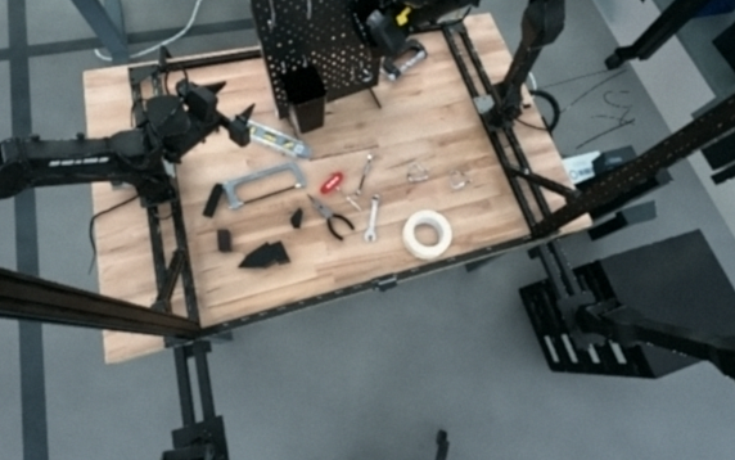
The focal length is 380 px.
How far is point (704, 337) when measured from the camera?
2.103 ft

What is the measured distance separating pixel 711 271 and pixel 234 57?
162.0 cm

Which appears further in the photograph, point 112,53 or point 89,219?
point 112,53

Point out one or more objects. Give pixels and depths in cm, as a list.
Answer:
- grey hacksaw (215,201): 95.0 cm
- blue spirit level (274,143): 101.6 cm

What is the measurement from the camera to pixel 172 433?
78.4 cm

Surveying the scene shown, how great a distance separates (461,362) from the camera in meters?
1.62

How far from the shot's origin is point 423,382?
158.2 cm

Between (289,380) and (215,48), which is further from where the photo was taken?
(215,48)

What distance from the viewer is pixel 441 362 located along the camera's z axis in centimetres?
161.1

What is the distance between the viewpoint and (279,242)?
35.79 inches

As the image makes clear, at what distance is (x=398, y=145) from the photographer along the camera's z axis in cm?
106.6

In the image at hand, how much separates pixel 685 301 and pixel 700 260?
16.4 cm

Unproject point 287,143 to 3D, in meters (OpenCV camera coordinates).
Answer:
(-0.217, -0.239, 1.038)

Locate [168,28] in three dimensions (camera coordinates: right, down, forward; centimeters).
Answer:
(-104.6, -106.9, 202.1)

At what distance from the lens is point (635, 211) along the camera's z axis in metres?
1.53

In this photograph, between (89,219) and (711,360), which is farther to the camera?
(89,219)

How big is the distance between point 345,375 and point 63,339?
110.1 centimetres

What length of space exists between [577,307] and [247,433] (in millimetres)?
1257
